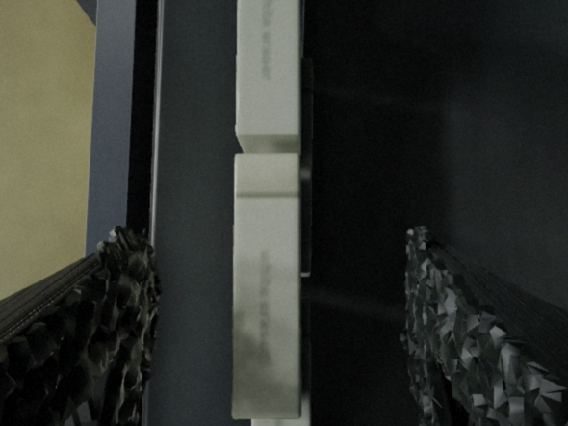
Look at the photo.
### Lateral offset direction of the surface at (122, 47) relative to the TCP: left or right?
From what I can see, left.

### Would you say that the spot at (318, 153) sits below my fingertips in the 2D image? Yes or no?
No.

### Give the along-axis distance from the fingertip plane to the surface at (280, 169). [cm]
0.6 centimeters ahead.

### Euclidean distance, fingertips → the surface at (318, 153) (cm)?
Around 4.0 centimeters to the surface at (318, 153).

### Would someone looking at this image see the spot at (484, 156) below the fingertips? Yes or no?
No.

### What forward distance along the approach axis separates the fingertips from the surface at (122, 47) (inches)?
2.6 inches.

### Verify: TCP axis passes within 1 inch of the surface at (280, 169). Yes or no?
yes

